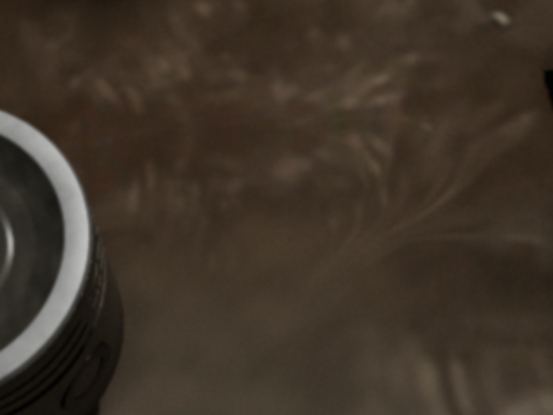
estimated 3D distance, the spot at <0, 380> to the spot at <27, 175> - 41 mm
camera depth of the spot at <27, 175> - 213 mm
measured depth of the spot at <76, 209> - 208 mm
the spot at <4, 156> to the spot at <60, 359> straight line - 40 mm
